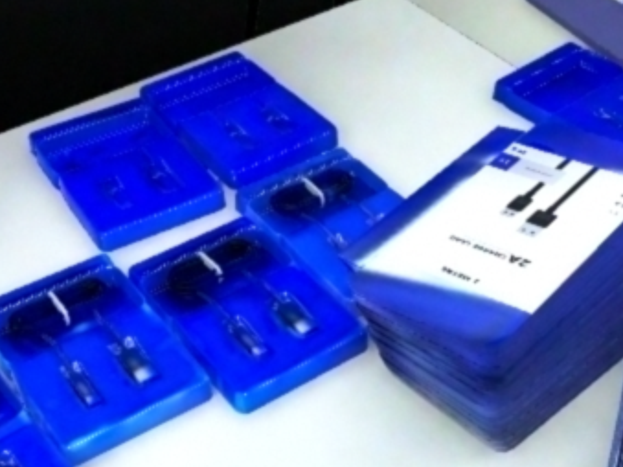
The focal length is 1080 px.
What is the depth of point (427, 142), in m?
0.860
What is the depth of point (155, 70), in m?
2.292
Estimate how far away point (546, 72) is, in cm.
90.9
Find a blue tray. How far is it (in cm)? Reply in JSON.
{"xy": [149, 197], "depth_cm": 78.6}
